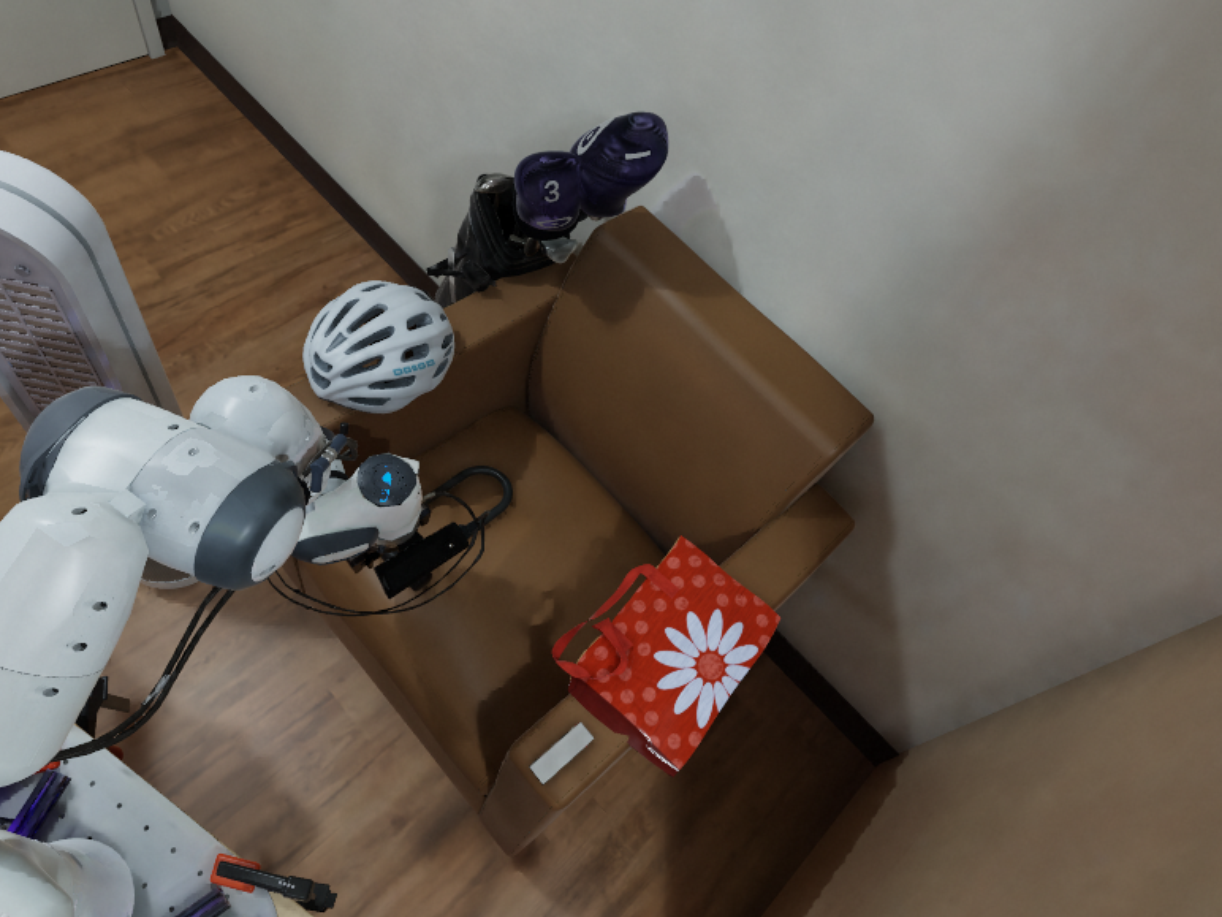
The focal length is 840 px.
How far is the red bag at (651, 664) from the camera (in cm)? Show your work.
Real size ≈ 29.0 cm
Opposite edges: (604, 723), (726, 572)
Size in pixels = sqrt((726 - 604)^2 + (723 - 572)^2) = 194 px
Distance from the camera = focal length * real size / size in pixels = 840 * 29.0 / 194 = 125.6 cm
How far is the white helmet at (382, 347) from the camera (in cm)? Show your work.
Real size ≈ 21.6 cm
Opposite edges: (310, 330), (449, 364)
Size in pixels = sqrt((449 - 310)^2 + (364 - 330)^2) = 143 px
Distance from the camera = focal length * real size / size in pixels = 840 * 21.6 / 143 = 126.9 cm
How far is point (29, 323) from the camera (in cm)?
113.9
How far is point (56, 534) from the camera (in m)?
0.560
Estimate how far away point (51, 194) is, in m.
1.023
